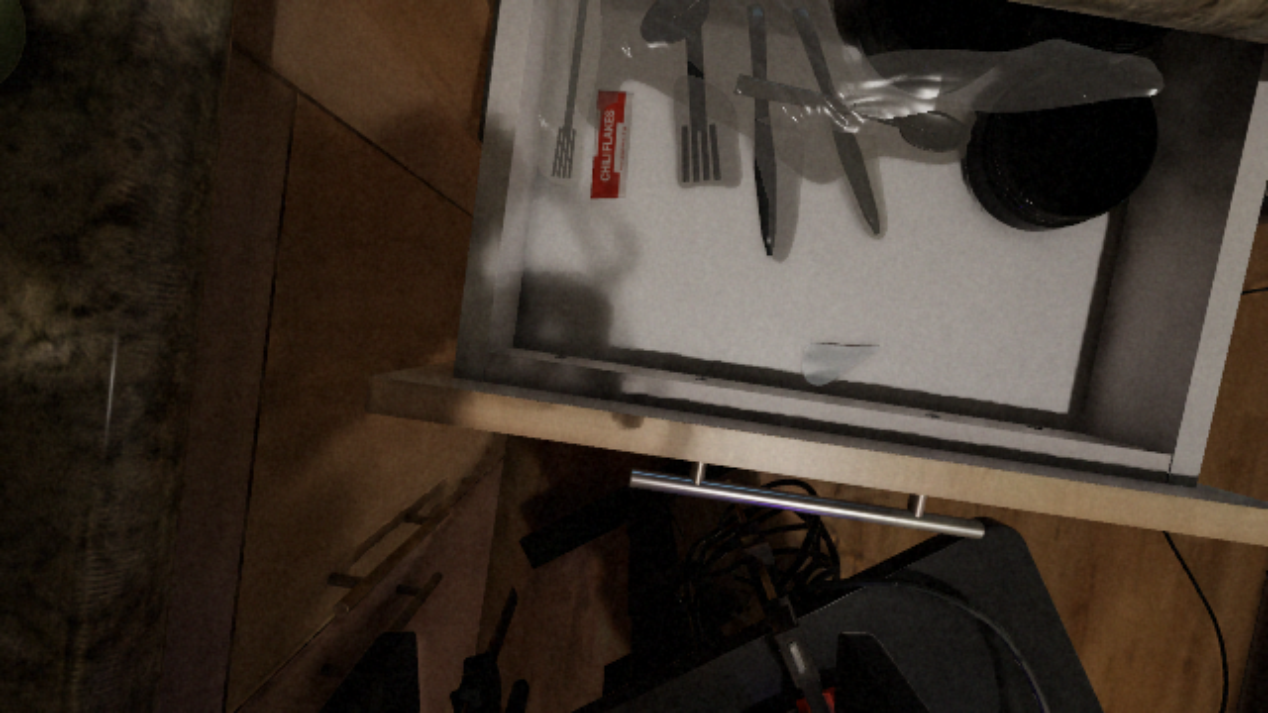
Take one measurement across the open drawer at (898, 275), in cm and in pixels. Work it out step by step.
Actual size ~ 41.3 cm
Opposite edges: (467, 255), (1242, 291)
Size in pixels = sqrt((1242 - 467)**2 + (291 - 255)**2) = 776 px
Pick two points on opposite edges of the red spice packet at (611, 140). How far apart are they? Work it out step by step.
Actual size ~ 5.8 cm
Opposite edges: (608, 197), (614, 103)
Size in pixels = sqrt((614 - 608)**2 + (197 - 103)**2) = 94 px
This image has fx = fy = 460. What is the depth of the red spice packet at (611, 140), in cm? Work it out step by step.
Depth = focal length * actual size / size in pixels = 460 * 5.8 / 94 = 28.4 cm
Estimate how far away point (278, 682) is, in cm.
34.0
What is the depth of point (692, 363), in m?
0.300
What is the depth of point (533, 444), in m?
1.035
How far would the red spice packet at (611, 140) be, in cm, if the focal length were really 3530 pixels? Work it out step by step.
Depth = focal length * actual size / size in pixels = 3530 * 5.8 / 94 = 217.8 cm
